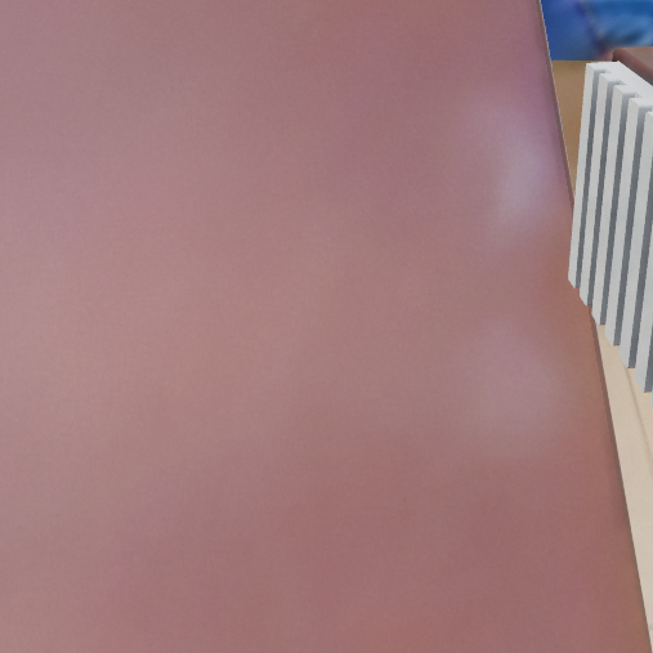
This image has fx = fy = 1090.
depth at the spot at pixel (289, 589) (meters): 0.36
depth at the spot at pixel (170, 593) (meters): 0.35
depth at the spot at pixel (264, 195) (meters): 0.41
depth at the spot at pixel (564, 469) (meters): 0.40
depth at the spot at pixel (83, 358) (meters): 0.37
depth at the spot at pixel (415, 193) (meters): 0.43
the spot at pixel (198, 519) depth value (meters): 0.36
